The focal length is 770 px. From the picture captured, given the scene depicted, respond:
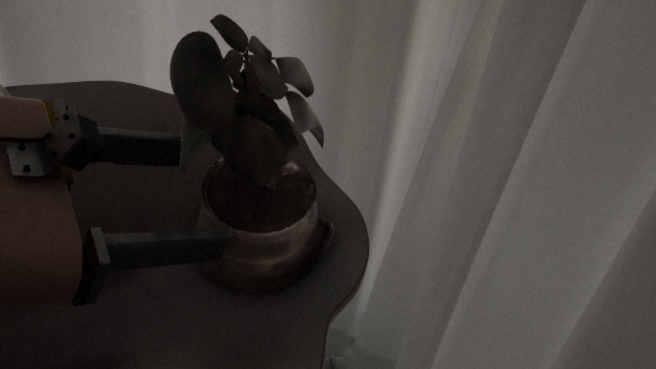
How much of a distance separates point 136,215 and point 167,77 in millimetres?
310

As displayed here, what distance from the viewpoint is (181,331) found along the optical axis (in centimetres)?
52.5

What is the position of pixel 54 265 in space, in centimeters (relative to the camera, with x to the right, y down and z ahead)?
(-14.5, 4.3, 40.9)

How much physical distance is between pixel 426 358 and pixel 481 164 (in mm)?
313

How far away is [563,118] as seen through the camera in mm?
486

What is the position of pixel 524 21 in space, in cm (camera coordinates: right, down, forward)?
(12.7, -10.6, 49.8)

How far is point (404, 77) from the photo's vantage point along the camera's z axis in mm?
726

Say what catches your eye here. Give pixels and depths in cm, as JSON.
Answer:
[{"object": "potted plant", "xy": [284, 191], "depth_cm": 53.5}]

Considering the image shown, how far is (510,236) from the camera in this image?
0.578 meters

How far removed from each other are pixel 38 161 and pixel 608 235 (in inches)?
15.05

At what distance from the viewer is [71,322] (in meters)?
0.525

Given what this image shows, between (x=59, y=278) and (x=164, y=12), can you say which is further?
(x=164, y=12)

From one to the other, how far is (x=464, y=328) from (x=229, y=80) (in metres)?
0.367

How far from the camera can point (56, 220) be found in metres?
0.421

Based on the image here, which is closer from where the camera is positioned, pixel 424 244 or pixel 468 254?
pixel 468 254

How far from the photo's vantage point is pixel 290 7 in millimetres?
681

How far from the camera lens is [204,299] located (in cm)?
54.3

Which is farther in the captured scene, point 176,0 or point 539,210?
point 176,0
